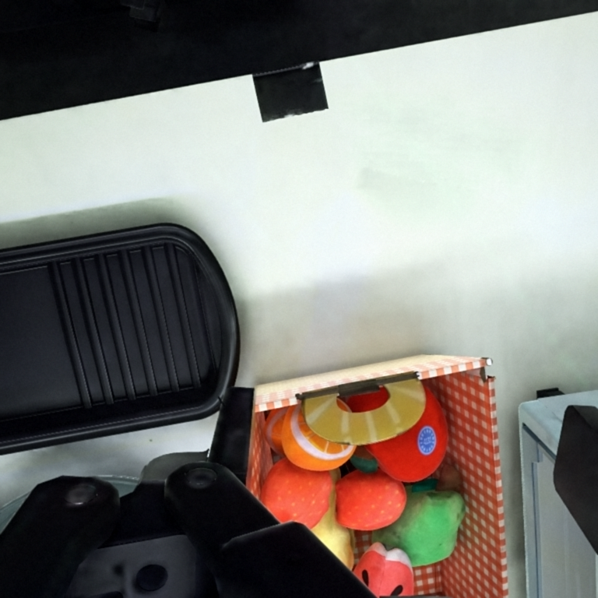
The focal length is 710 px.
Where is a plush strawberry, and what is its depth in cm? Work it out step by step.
Pixel: (378, 498)
Edge pixels: (335, 500), (406, 498)
Span in the image = sqrt((406 - 335)**2 + (500 - 498)**2) = 71 px
True span ~ 5.4 cm
Depth = focal length * true span / span in the image = 710 * 5.4 / 71 = 54.0 cm
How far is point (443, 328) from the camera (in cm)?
57.2
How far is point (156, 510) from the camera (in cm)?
11.5
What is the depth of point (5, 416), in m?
0.554
